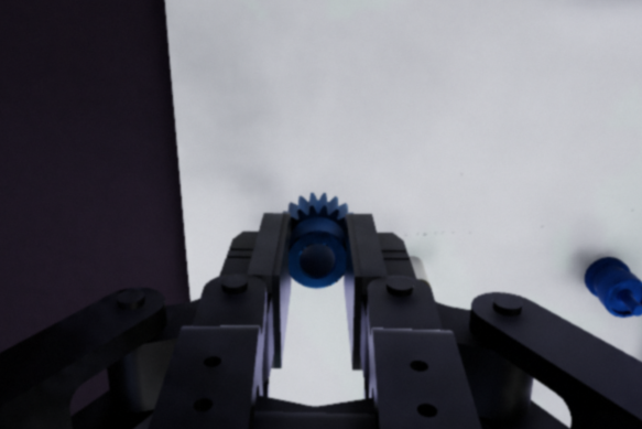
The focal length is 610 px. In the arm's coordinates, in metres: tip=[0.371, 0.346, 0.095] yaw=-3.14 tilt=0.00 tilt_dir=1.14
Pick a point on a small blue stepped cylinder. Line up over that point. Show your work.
Small blue stepped cylinder: pixel (610, 290)
Going straight down, the gripper lands at: (318, 195)
Error right in the image ≈ 0.090 m
Error up in the image ≈ -0.025 m
Image right, in the arm's axes = (cos(yaw), sin(yaw)) = (cos(-3.14), sin(-3.14)) = (-1.000, -0.002)
Image up, in the arm's axes = (-sin(yaw), cos(yaw)) = (0.002, -1.000)
Move = error right × image right + error up × image up = 0.090 × (-1.000, -0.002) + (-0.025) × (0.002, -1.000) = (-0.090, 0.025) m
Target = tip + move = (0.371, 0.346) + (-0.090, 0.025) = (0.281, 0.371) m
Length of the move = √((-0.090)² + 0.025²) = 0.093 m
Lined up before the move (within 0.02 m)? 0.093 ≥ 0.02, so no
